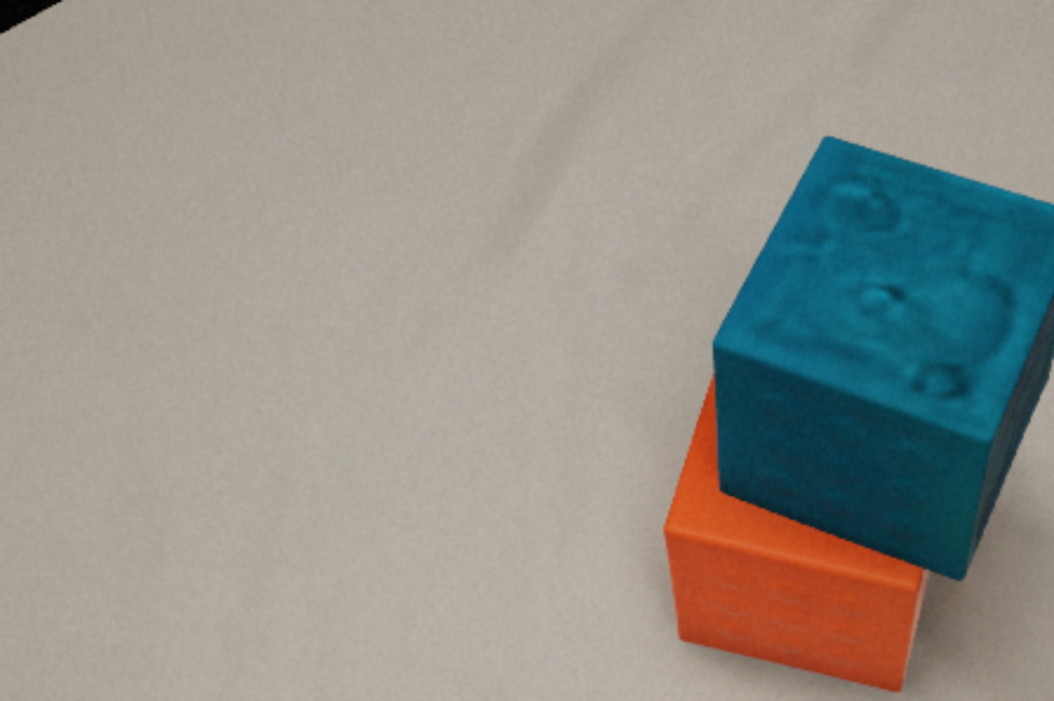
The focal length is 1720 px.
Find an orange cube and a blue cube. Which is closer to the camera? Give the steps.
Orange cube: pixel (763, 570), depth ≈ 35.6 cm
Blue cube: pixel (944, 290), depth ≈ 31.2 cm
Compare the depths: 31.2 < 35.6
Closer to the camera: blue cube
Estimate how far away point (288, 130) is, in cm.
49.1
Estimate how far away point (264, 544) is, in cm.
42.4
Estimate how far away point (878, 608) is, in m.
0.35
